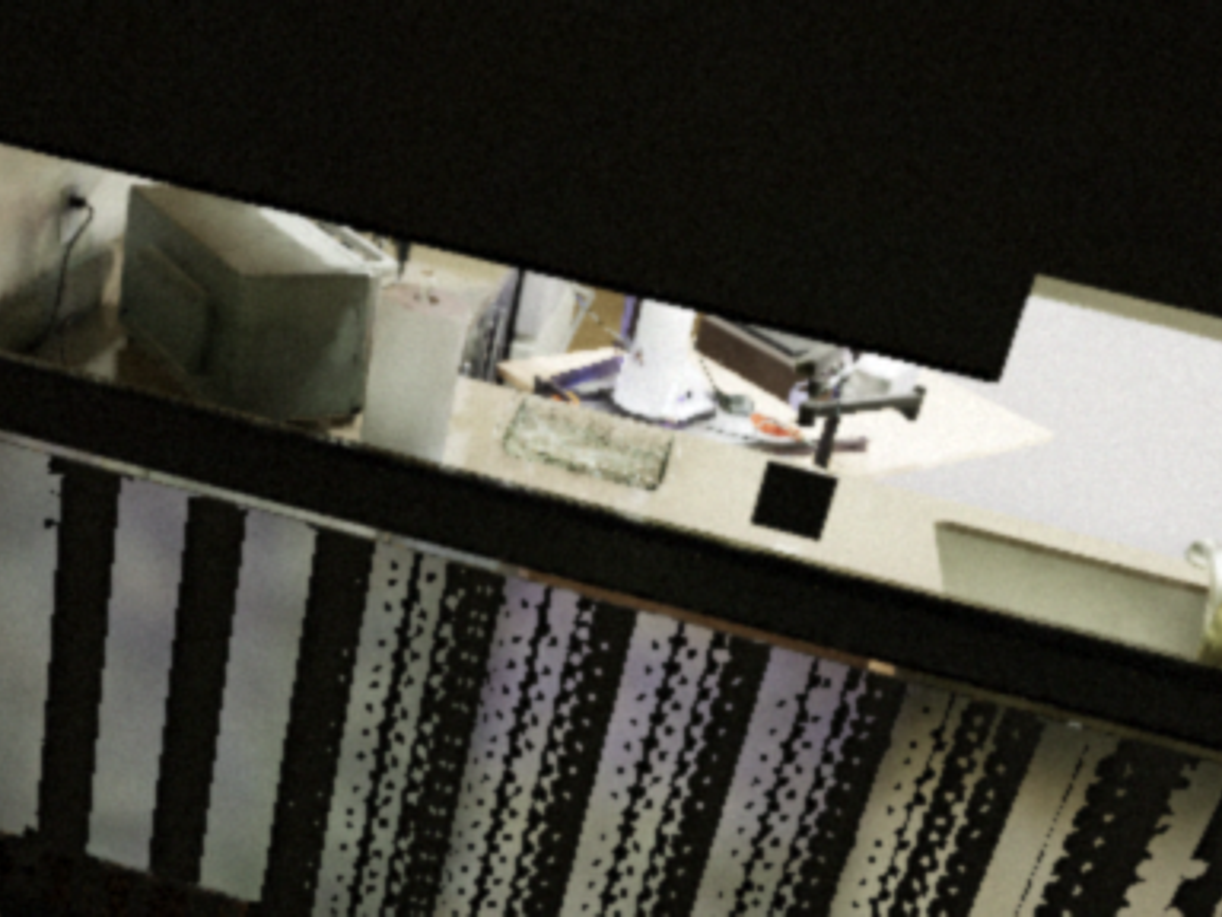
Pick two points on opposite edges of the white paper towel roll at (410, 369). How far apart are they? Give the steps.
Actual size ≈ 13.0 cm
Edges: (372, 363), (458, 378)
Size in the image = √((458 − 372)² + (378 − 363)²) = 87 px
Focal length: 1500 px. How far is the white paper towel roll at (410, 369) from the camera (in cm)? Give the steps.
Distance = focal length × actual size ÷ size in the image = 1500 × 13.0 ÷ 87 = 224.1 cm
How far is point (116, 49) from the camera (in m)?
2.041
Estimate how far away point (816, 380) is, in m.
2.605
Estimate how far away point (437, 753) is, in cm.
239.7
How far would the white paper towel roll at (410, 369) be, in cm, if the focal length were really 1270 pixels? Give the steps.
Distance = focal length × actual size ÷ size in the image = 1270 × 13.0 ÷ 87 = 189.8 cm
